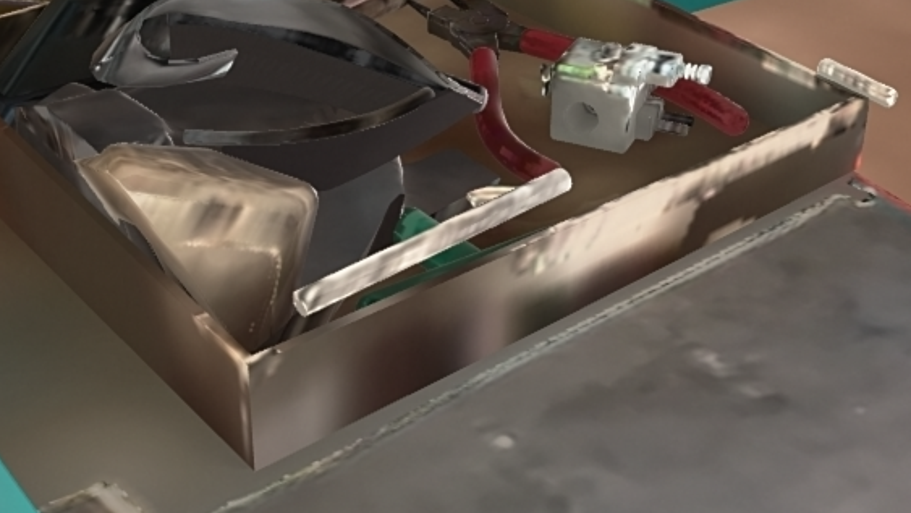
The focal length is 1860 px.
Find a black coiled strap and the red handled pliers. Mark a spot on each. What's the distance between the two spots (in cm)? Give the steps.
Black coiled strap: pixel (326, 36), depth ≈ 68.8 cm
Red handled pliers: pixel (486, 21), depth ≈ 78.4 cm
Gap across the image ≈ 6.8 cm
Depth gap = 78.4 - 68.8 = 9.6 cm
Total distance = sqrt(gap across the image^2 + depth gap^2) = sqrt(6.8^2 + 9.6^2) = 11.8 cm
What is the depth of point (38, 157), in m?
0.634
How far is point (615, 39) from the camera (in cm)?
77.3
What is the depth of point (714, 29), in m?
0.728
